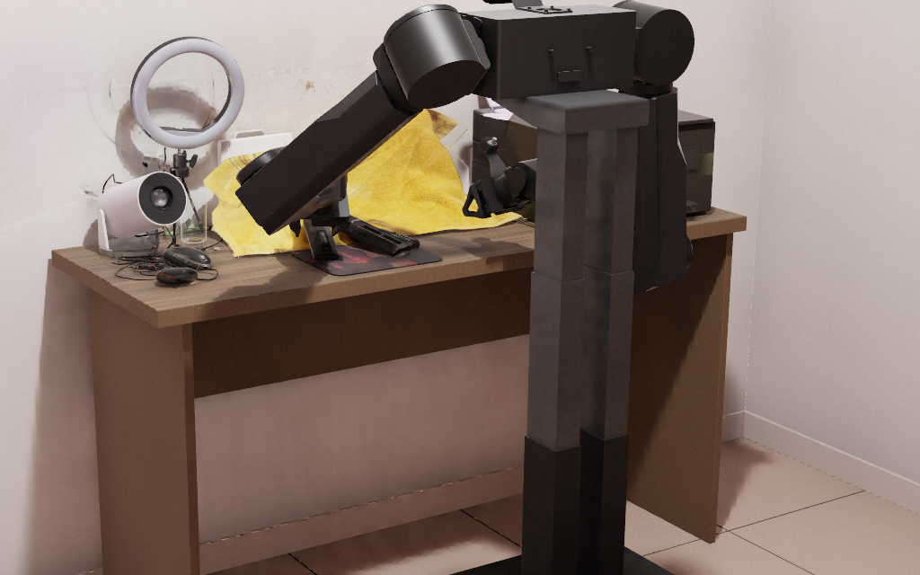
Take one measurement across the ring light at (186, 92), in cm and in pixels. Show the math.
Actual size: about 21.6 cm
Opposite edges: (155, 140), (219, 44)
Size in the image = sqrt((219 - 155)^2 + (140 - 44)^2) = 115 px
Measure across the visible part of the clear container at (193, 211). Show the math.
Actual size: about 10.3 cm
Opposite edges: (193, 243), (194, 191)
Size in the image = sqrt((194 - 193)^2 + (243 - 191)^2) = 52 px
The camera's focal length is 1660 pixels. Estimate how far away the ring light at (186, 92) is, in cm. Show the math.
Depth = focal length * actual size / size in the image = 1660 * 21.6 / 115 = 311.8 cm
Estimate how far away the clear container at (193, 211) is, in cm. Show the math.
Depth = focal length * actual size / size in the image = 1660 * 10.3 / 52 = 328.8 cm
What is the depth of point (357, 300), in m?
3.463
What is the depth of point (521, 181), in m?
2.949
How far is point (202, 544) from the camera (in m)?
3.449
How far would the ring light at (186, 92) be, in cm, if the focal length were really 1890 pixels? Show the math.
Depth = focal length * actual size / size in the image = 1890 * 21.6 / 115 = 355.0 cm
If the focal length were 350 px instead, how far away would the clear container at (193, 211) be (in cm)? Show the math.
Depth = focal length * actual size / size in the image = 350 * 10.3 / 52 = 69.3 cm
